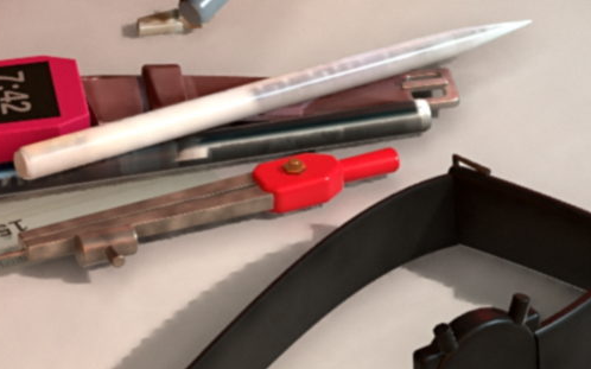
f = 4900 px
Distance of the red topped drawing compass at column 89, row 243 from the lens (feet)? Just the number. 3.8
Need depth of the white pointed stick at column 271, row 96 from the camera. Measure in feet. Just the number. 4.0
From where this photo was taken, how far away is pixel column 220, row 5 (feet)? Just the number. 3.7
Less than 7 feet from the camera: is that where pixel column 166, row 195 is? yes
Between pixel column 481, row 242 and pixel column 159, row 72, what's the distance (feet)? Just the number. 0.4
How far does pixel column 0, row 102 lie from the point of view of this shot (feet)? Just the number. 4.0
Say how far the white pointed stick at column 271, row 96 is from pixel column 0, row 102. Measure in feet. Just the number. 0.2
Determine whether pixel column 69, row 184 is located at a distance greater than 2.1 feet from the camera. yes
